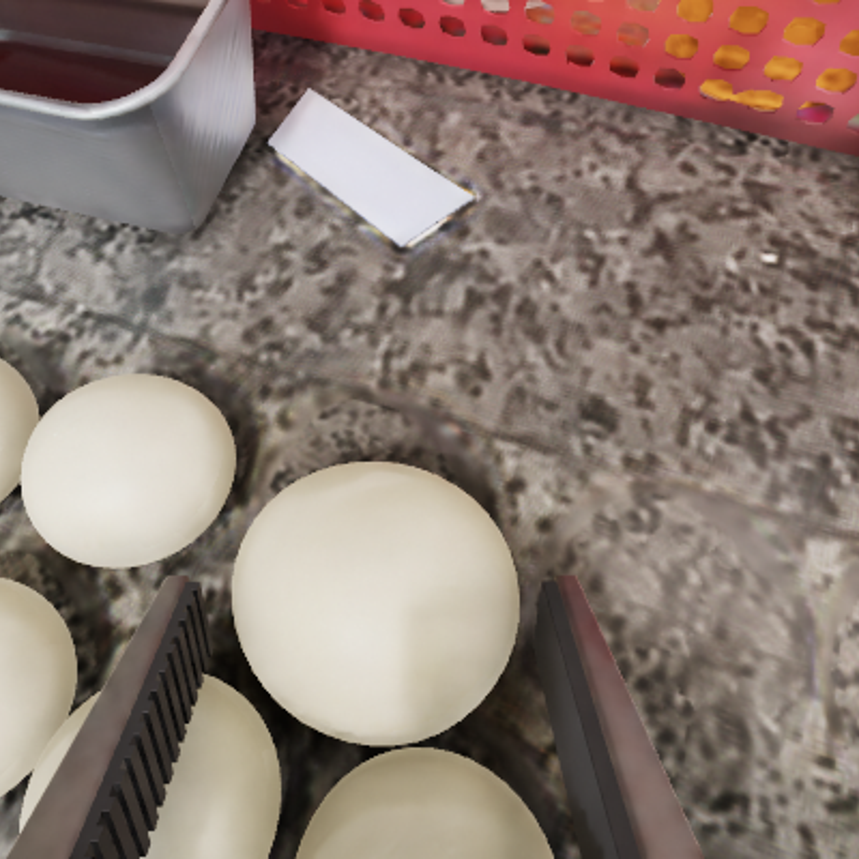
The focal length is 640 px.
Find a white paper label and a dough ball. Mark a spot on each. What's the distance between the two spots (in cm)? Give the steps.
White paper label: at (351, 147), depth: about 22.9 cm
Dough ball: at (385, 606), depth: about 12.7 cm
Offset across the image: about 13.6 cm
Depth offset = 22.9 - 12.7 = 10.2 cm
Straight-line distance = sqrt(offset across the image^2 + depth offset^2) = sqrt(13.6^2 + 10.2^2) = 17.0 cm
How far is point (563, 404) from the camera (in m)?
0.186
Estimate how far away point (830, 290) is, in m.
0.195
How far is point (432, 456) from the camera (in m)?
0.183
